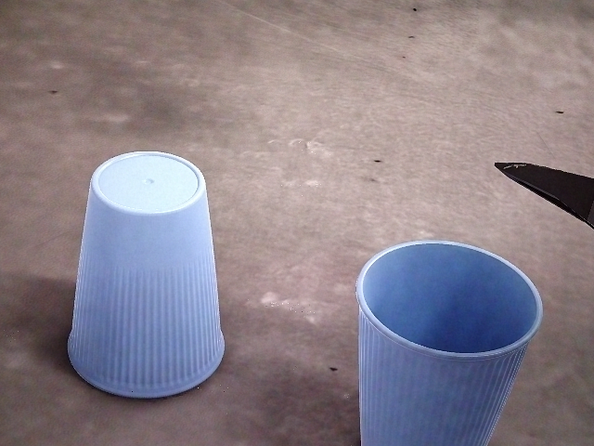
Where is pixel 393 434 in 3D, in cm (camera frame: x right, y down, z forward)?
(4.4, 9.6, 56.2)

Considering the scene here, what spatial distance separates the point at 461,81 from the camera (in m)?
0.941

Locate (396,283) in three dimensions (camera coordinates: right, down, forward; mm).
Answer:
(47, 29, 587)

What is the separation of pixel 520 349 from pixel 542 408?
12.8cm

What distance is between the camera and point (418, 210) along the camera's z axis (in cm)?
79.3

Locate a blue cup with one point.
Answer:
(446, 377)

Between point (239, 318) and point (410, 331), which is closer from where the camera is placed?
point (410, 331)

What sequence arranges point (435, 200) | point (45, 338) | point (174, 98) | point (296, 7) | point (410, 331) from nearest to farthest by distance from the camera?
point (410, 331) → point (45, 338) → point (435, 200) → point (174, 98) → point (296, 7)

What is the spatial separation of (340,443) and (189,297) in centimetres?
10.4

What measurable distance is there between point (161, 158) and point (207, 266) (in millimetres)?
59

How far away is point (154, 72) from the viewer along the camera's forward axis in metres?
0.914

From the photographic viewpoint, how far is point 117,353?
622 millimetres

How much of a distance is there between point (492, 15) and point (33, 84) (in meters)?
0.391

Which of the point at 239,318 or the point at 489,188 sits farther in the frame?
the point at 489,188

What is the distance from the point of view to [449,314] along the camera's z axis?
1.970ft

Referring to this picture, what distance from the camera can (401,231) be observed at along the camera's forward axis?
2.534 feet

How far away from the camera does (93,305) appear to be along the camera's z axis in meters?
0.617

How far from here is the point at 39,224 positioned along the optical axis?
2.458 ft
